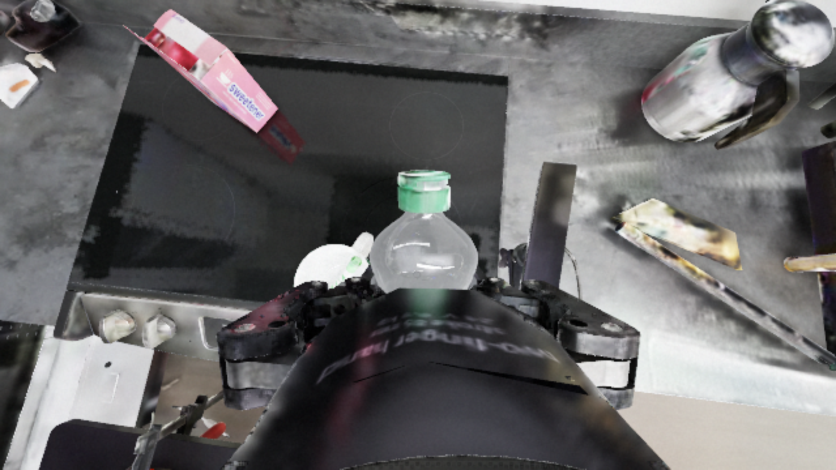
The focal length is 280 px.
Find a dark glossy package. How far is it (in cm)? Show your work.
Position in the image: (50, 21)
Edges: (9, 40), (63, 7)
Span in the image = sqrt((63 - 9)**2 + (40 - 7)**2) = 63 px
True span ~ 12.9 cm
Depth = focal length * true span / span in the image = 280 * 12.9 / 63 = 57.3 cm
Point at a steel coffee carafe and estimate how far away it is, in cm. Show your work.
Position in the image: (719, 99)
Edges: (717, 35), (771, 127)
Span in the image = sqrt((771 - 717)**2 + (127 - 35)**2) = 107 px
True span ~ 18.1 cm
Depth = focal length * true span / span in the image = 280 * 18.1 / 107 = 47.4 cm
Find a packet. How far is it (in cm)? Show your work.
Position in the image: (656, 223)
Edges: (631, 208), (739, 252)
Span in the image = sqrt((739 - 631)**2 + (252 - 208)**2) = 117 px
True span ~ 20.8 cm
Depth = focal length * true span / span in the image = 280 * 20.8 / 117 = 49.8 cm
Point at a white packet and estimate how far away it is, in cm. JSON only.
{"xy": [16, 77], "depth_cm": 57.6}
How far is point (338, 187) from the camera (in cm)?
54.2
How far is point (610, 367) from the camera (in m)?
0.09
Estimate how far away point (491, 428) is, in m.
0.03
